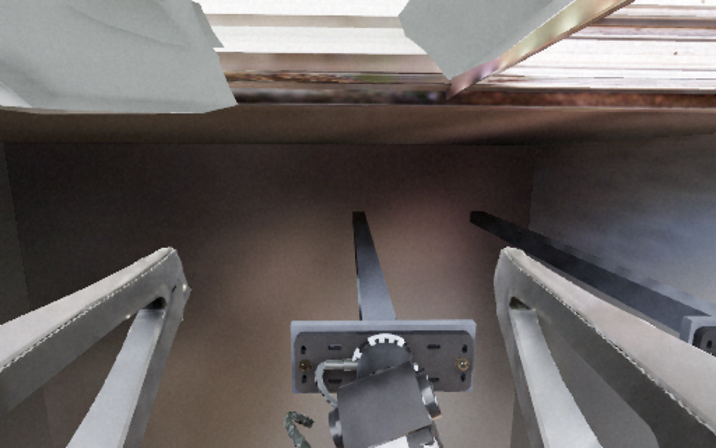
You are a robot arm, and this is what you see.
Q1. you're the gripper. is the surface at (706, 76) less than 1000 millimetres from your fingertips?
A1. Yes

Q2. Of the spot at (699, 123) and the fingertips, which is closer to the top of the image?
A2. The spot at (699, 123)

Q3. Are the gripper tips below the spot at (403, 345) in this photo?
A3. No

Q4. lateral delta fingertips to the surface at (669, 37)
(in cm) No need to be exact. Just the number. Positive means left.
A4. -29

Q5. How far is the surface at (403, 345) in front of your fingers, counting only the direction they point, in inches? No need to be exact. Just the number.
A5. 6

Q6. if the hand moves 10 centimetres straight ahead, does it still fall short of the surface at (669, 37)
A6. Yes

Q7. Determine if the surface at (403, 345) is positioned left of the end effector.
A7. No

